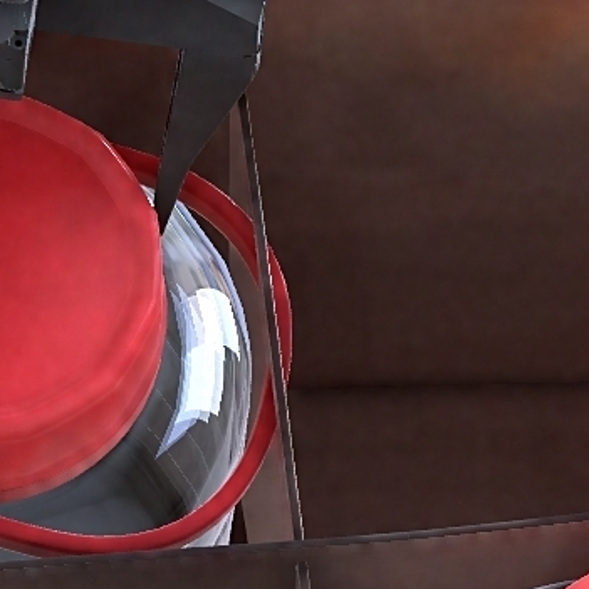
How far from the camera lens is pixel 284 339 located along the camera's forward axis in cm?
122.5

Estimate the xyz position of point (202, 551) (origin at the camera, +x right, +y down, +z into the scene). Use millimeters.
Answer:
(-25, 70, 1175)

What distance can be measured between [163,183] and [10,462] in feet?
0.287

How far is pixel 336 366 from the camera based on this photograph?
58.51 inches

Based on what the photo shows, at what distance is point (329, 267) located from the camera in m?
1.428

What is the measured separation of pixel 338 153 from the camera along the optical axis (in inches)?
53.72

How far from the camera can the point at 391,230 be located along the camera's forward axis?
55.52 inches

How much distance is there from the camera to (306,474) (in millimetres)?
1483

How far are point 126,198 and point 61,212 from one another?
1.8cm

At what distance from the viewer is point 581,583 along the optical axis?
1151 mm

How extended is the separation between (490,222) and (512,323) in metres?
0.069

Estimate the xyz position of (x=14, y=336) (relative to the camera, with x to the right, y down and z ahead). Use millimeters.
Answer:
(-76, 11, 1170)

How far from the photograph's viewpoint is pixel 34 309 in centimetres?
117.4

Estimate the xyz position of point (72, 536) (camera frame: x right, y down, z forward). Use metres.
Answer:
(-0.061, 0.067, 1.191)

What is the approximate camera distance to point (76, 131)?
119.4 cm
